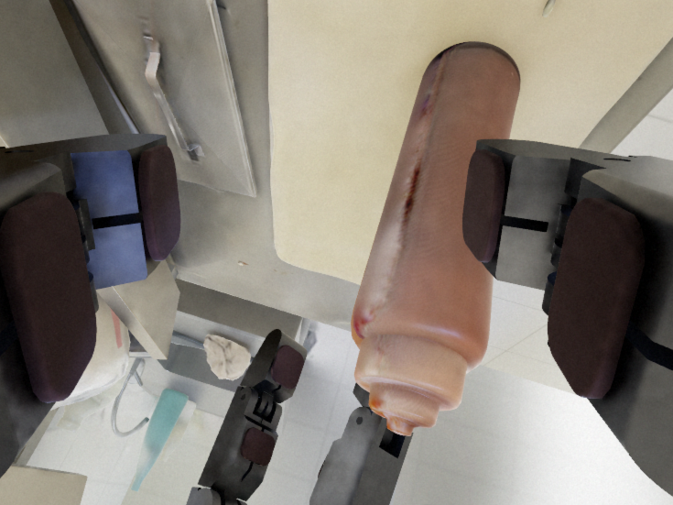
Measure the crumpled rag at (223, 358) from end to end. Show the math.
Actual span ≈ 11.0 cm
Opposite edges: (205, 349), (245, 369)
Span in the image = √((245 - 205)² + (369 - 349)²) = 45 px
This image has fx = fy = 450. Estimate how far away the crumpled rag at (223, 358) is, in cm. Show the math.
Depth = focal length · actual span / span in the image = 450 · 11.0 / 45 = 110.0 cm
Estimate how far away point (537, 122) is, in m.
0.341
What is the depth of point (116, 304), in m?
0.546
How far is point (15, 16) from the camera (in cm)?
30.1
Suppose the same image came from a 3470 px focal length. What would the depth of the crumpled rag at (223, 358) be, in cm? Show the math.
Depth = focal length · actual span / span in the image = 3470 · 11.0 / 45 = 848.2 cm
